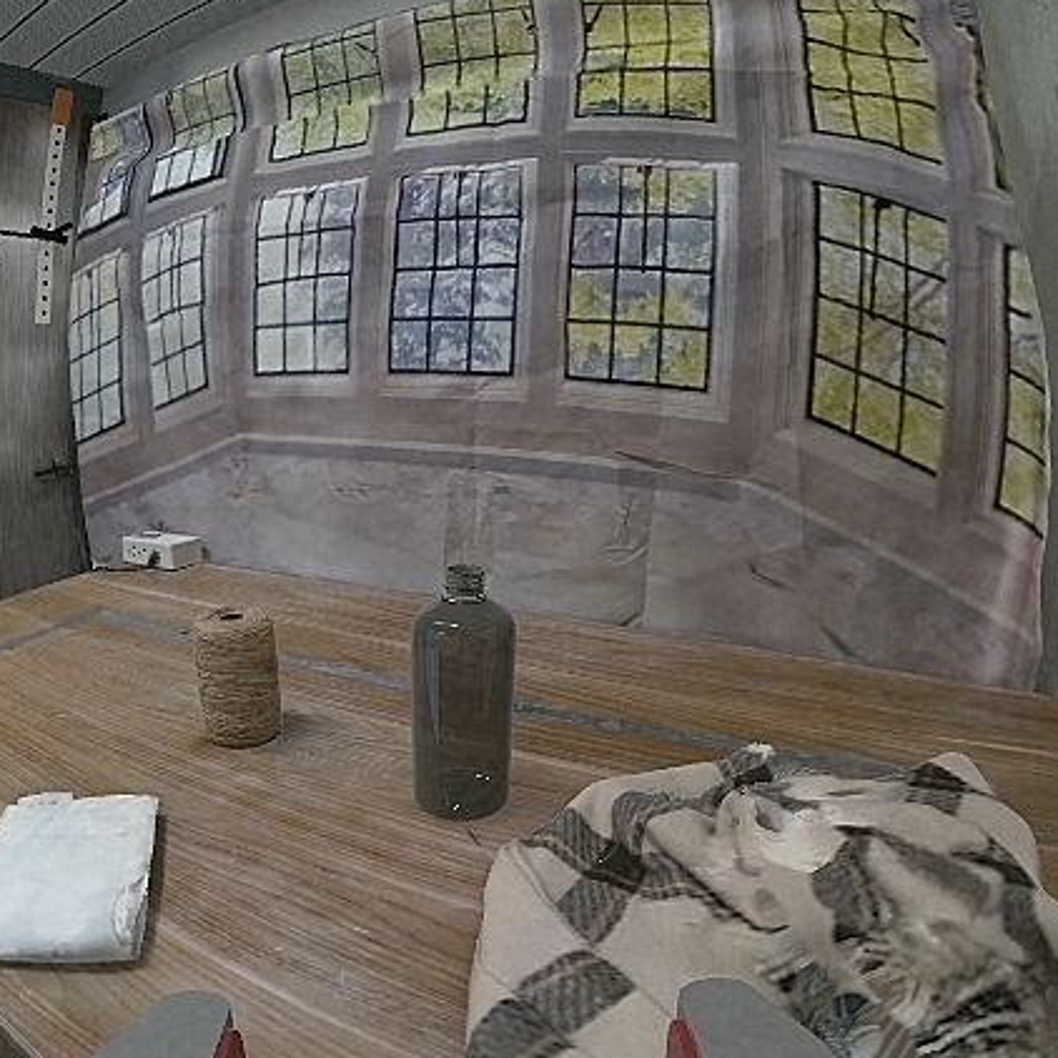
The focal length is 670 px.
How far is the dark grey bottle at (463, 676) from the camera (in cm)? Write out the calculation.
True size ~ 17.0 cm
Edge pixels: (463, 564), (463, 822)
Size in the image = 822 - 564 = 258 px
Distance = focal length * true size / size in the image = 670 * 17.0 / 258 = 44.1 cm
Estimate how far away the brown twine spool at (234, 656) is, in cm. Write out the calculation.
True size ~ 11.7 cm
Edge pixels: (230, 606), (244, 749)
Size in the image = sqrt((244 - 230)**2 + (749 - 606)**2) = 144 px
Distance = focal length * true size / size in the image = 670 * 11.7 / 144 = 54.4 cm
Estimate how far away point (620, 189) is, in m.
0.670
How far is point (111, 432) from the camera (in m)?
1.124
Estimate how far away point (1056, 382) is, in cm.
66.3
